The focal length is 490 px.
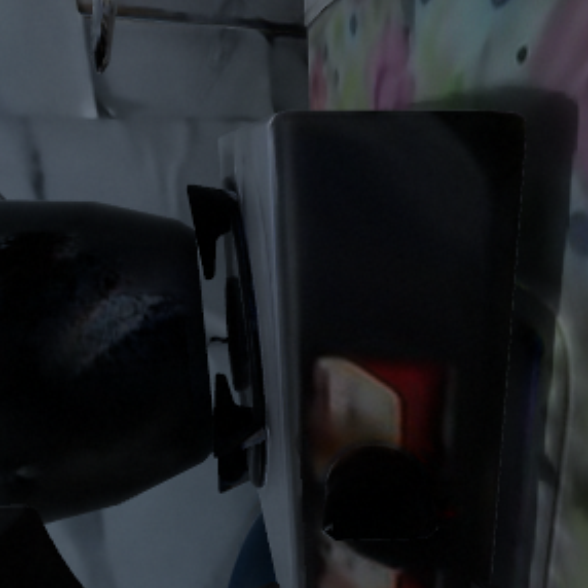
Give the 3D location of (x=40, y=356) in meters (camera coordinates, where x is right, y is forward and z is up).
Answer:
(-0.116, 0.262, -0.030)

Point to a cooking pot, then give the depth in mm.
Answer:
[40, 403], 262 mm

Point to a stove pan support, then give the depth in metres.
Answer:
(241, 465), 0.387 metres

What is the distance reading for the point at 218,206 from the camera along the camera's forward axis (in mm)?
293

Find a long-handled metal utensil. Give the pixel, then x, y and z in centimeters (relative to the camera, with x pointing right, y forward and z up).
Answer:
(109,1), at (-7.4, 22.4, 12.5)

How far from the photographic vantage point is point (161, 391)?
0.283 m

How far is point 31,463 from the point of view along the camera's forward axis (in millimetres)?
270

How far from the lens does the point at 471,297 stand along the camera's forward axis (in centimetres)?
15.4

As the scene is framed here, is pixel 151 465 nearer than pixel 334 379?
No

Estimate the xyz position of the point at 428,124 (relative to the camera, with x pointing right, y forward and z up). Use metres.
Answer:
(0.043, 0.143, 0.051)

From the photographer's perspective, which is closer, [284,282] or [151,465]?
[284,282]

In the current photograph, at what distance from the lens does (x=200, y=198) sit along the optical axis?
0.944 feet

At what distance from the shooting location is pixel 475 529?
0.180 meters

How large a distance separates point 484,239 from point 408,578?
13.9 centimetres

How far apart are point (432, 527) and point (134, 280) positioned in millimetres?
200

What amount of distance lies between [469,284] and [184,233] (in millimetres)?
219

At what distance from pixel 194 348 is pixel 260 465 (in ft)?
0.255

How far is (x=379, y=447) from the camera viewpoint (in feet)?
0.582

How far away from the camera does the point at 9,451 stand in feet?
0.868
